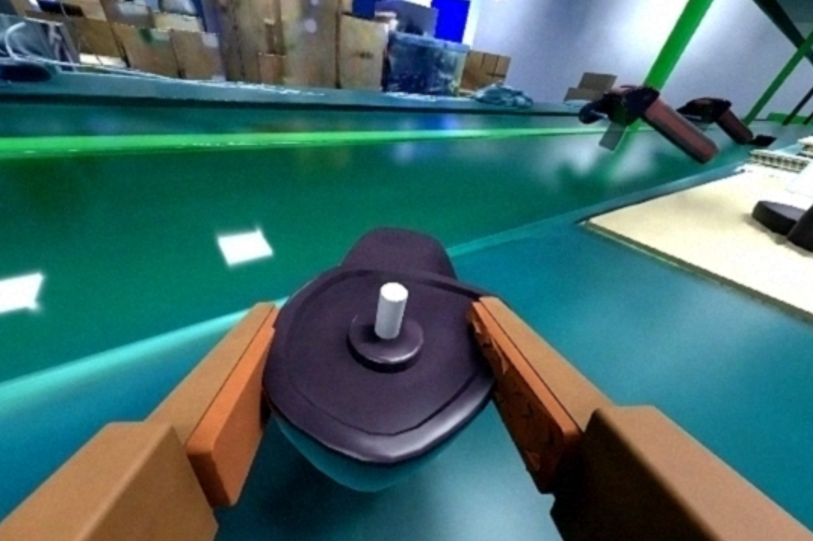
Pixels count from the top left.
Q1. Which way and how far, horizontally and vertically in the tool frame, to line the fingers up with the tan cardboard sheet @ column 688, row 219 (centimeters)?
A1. Right by 28.3 centimeters / down by 1.4 centimeters.

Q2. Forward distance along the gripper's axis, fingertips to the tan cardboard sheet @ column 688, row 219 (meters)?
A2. 0.193 meters.

